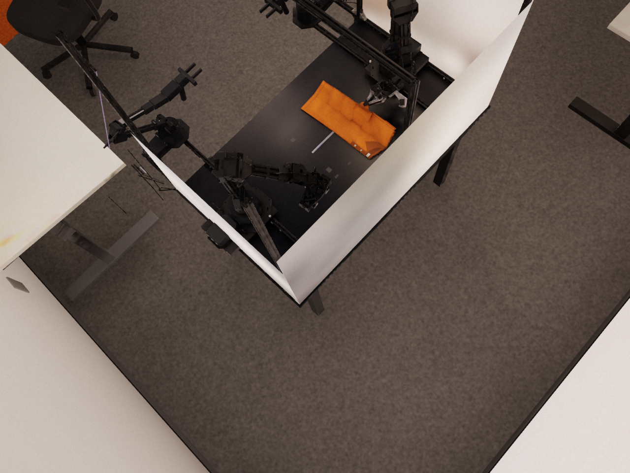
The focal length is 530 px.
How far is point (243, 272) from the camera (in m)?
2.957
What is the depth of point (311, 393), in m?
2.726
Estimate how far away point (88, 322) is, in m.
2.934
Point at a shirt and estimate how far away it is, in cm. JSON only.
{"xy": [362, 129], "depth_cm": 233.0}
